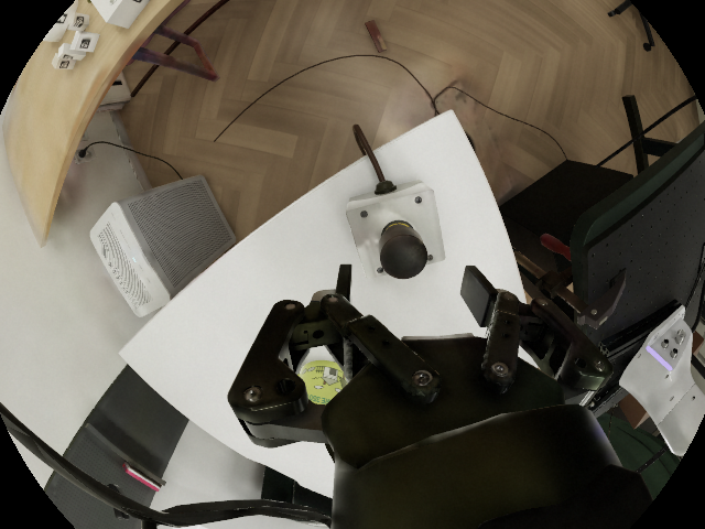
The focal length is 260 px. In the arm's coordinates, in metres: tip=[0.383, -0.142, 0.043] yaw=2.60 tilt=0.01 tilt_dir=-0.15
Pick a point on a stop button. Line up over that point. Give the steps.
Stop button: at (392, 231)
Where the gripper would land: (401, 256)
Offset right in the image ≈ -0.006 m
Offset up in the image ≈ 0.014 m
Image right, in the arm's axes = (cos(yaw), sin(yaw)) = (cos(2.60), sin(2.60)) = (-0.857, 0.516)
Image up, in the arm's axes = (-sin(yaw), cos(yaw)) = (-0.516, -0.857)
Move = offset right * image right + offset up * image up = -0.006 * (-0.857, 0.516) + 0.014 * (-0.516, -0.857) = (-0.002, -0.015) m
Goal = tip + move = (0.383, -0.142) + (-0.002, -0.015) = (0.381, -0.157) m
Length of the move = sqrt((-0.002)^2 + (-0.015)^2) = 0.015 m
Lined up already (within 0.02 m)? 0.015 < 0.02, so yes
